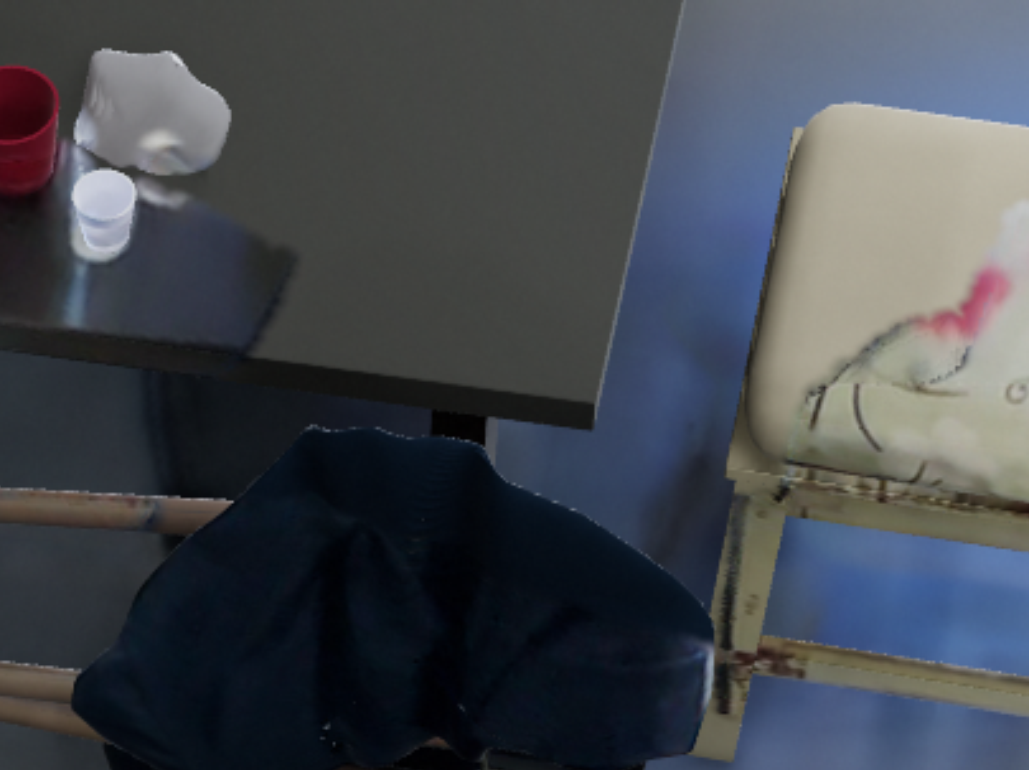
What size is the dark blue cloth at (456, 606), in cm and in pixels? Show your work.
True span: about 40.3 cm
Opposite edges: (114, 642), (680, 583)
Span in the image = sqrt((680 - 114)^2 + (642 - 583)^2) = 569 px
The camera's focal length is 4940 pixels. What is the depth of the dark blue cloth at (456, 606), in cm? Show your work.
Depth = focal length * true span / span in the image = 4940 * 40.3 / 569 = 349.9 cm
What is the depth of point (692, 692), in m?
3.43
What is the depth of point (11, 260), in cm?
377.5
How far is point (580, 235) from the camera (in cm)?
374.1
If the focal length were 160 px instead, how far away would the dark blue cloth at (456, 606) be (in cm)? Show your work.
Depth = focal length * true span / span in the image = 160 * 40.3 / 569 = 11.3 cm
